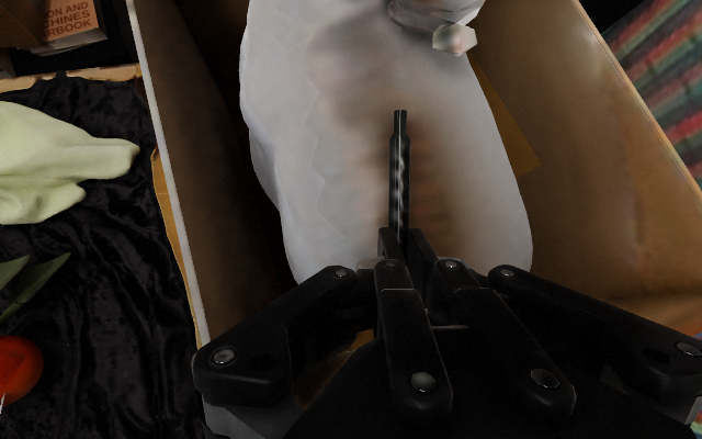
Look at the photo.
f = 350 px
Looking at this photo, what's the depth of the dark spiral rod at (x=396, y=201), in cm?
16.5 centimeters

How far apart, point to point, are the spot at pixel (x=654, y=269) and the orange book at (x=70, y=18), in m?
1.305 meters

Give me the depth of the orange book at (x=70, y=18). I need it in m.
0.937 meters

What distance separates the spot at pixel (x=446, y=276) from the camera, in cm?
11.9 centimeters

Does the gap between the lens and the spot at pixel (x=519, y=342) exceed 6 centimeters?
yes

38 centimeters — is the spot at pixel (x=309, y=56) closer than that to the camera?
yes

